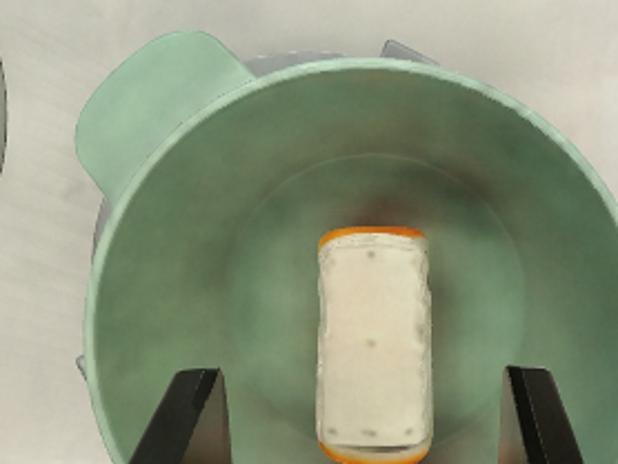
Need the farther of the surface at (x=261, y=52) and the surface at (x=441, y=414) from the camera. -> the surface at (x=261, y=52)
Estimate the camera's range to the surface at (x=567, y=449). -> 8.3 centimetres
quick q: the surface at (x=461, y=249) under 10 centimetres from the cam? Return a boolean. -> false
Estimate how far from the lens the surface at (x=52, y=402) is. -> 24.0 centimetres
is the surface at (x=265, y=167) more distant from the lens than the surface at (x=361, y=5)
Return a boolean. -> false
